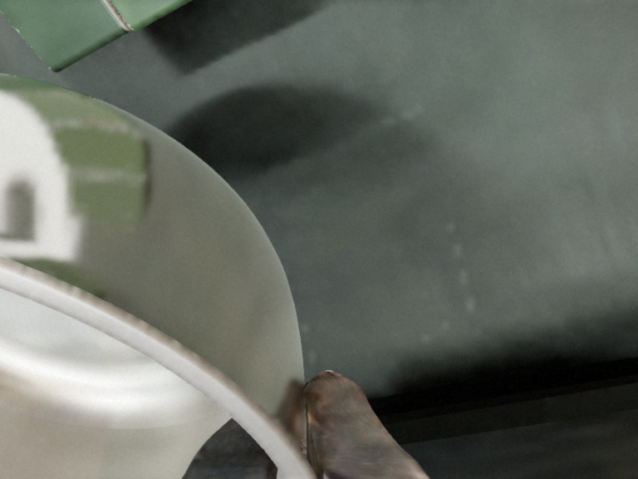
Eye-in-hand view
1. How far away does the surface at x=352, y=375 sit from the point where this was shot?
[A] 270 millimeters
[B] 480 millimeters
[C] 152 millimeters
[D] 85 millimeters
A
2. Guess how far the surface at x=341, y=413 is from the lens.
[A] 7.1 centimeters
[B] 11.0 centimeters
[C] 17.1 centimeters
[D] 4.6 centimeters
B
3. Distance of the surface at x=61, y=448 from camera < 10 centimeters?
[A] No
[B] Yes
A
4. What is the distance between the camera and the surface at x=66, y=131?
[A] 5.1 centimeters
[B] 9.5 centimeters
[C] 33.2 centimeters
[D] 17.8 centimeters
B
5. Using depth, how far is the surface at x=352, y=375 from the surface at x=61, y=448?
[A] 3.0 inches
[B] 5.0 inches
B
